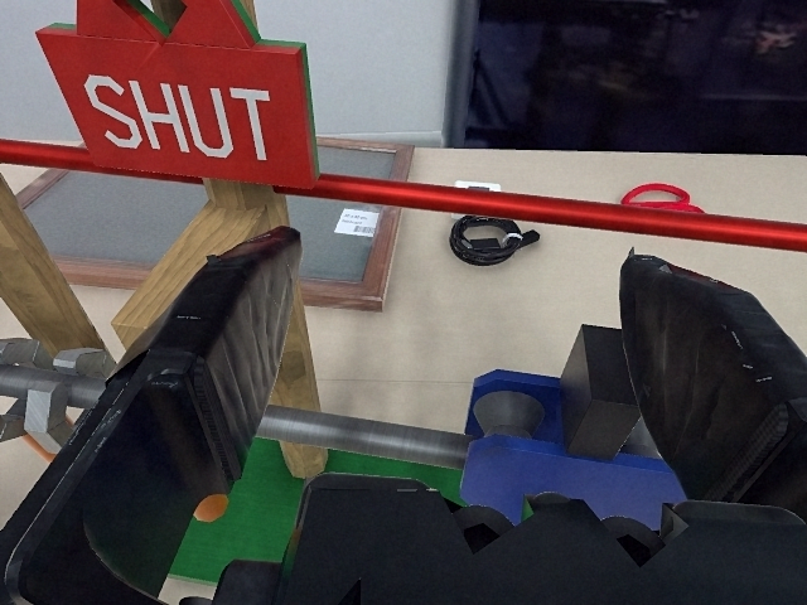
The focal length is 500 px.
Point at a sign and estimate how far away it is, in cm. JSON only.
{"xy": [246, 81], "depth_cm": 12.0}
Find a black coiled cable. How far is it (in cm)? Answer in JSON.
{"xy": [486, 251], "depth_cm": 45.0}
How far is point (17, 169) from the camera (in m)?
0.559
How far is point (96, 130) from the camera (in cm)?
13.7
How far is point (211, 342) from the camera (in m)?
0.067
